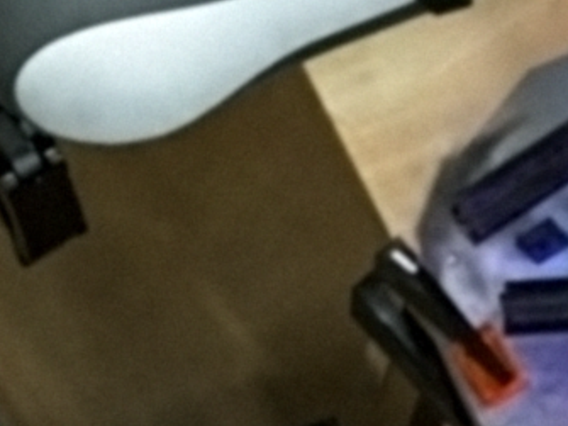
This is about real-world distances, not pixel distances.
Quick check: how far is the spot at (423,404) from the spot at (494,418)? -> approx 0.3 meters
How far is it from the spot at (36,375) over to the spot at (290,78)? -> About 0.4 meters apart.
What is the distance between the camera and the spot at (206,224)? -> It's roughly 2.4 meters from the lens.
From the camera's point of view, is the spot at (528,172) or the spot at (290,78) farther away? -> The spot at (290,78) is the farther one.
